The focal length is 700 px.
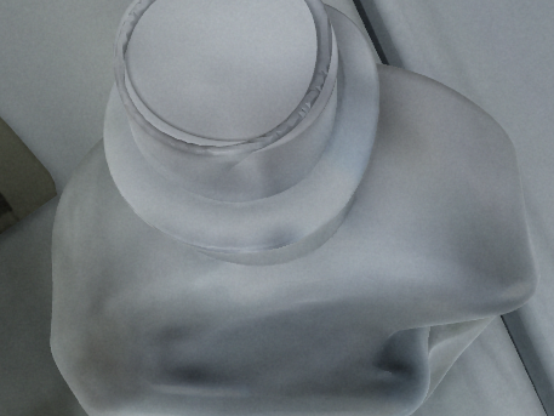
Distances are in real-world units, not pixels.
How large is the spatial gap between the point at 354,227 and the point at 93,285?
0.07m

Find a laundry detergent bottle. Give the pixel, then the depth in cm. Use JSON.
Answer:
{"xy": [278, 302], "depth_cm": 17.6}

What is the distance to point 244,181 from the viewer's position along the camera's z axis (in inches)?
5.35

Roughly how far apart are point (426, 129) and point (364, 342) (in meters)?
0.07

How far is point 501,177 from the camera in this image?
212 millimetres

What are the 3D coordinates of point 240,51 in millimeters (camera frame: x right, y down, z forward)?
(-7, -31, 138)

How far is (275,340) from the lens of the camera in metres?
0.19

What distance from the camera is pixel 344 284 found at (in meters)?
0.18

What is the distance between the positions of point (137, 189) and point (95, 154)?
0.231 ft

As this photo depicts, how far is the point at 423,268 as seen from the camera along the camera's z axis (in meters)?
0.18

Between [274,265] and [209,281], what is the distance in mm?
16

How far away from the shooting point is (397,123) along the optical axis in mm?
191

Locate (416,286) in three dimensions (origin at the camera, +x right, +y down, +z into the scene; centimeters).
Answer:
(3.6, 2.0, 18.2)

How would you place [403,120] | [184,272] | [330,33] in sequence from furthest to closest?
[403,120]
[184,272]
[330,33]

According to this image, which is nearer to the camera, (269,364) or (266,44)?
(266,44)

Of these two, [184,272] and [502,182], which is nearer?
[184,272]

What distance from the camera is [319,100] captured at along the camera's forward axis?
131mm

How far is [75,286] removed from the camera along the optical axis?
21.3 cm
